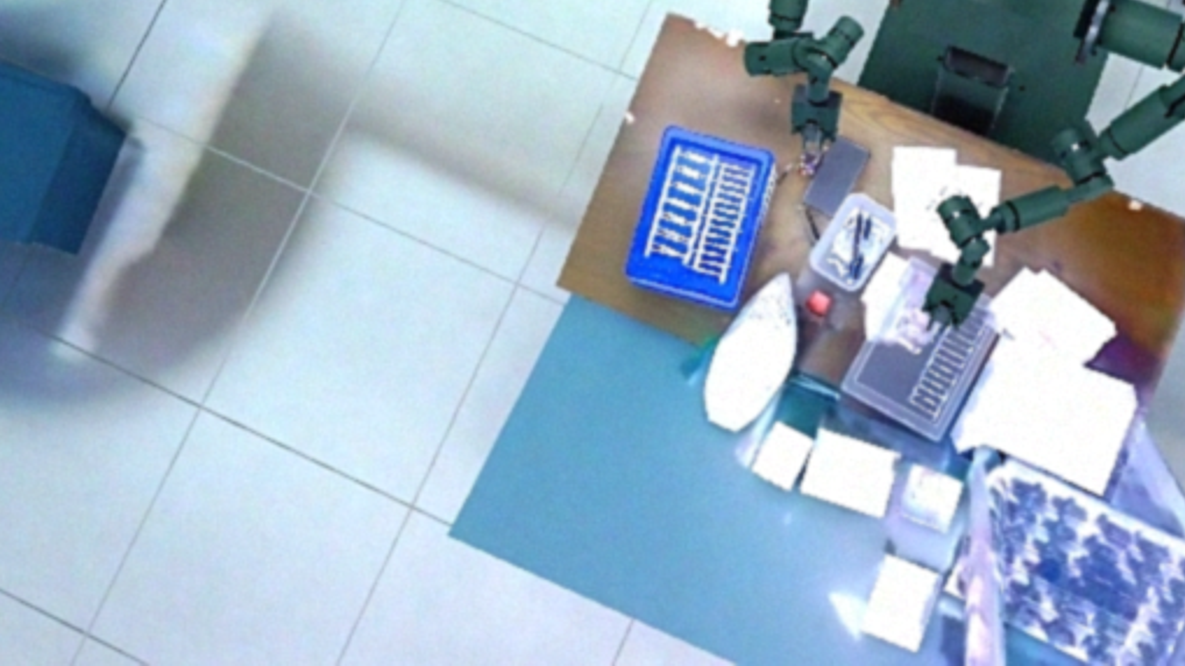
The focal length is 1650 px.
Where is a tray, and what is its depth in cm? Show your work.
Position in the image: (1130, 581)
Opposite edges: (1003, 536), (1182, 623)
Span in the image = √((1182 - 1003)² + (623 - 536)²) = 199 px
True span ≈ 37.8 cm
Distance from the camera = focal length × true span / span in the image = 1650 × 37.8 / 199 = 313.4 cm
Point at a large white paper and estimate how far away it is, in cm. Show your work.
Position in the image: (1009, 417)
Opposite edges: (970, 392), (1121, 444)
Span in the image = √((1121 - 970)² + (444 - 392)²) = 160 px
True span ≈ 31.4 cm
Distance from the camera = focal length × true span / span in the image = 1650 × 31.4 / 160 = 323.8 cm
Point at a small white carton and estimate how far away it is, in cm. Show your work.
Position in the image: (785, 445)
Opposite edges: (770, 481), (795, 430)
Span in the image = √((795 - 770)² + (481 - 430)²) = 57 px
True span ≈ 11.3 cm
Distance from the camera = focal length × true span / span in the image = 1650 × 11.3 / 57 = 327.1 cm
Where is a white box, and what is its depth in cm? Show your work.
Position in the image: (897, 581)
Opposite edges: (888, 639), (914, 565)
Span in the image = √((914 - 888)² + (639 - 565)²) = 78 px
True span ≈ 15.1 cm
Distance from the camera = focal length × true span / span in the image = 1650 × 15.1 / 78 = 319.4 cm
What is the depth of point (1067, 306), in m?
3.365
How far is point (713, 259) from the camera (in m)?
3.290
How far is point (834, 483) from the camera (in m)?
3.267
